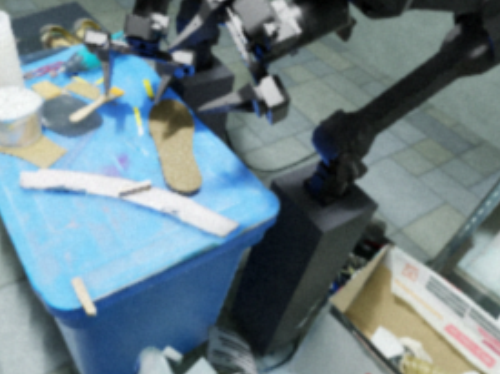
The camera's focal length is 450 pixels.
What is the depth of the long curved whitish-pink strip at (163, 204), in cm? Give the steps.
Physical span ≈ 35.6 cm
Opposite edges: (31, 172), (239, 223)
Span in the image = sqrt((239 - 31)^2 + (223 - 172)^2) = 214 px
Distance = focal length * physical span / span in the image = 450 * 35.6 / 214 = 74.9 cm
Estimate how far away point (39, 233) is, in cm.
67.6
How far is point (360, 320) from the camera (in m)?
1.176
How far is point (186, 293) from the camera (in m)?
0.819
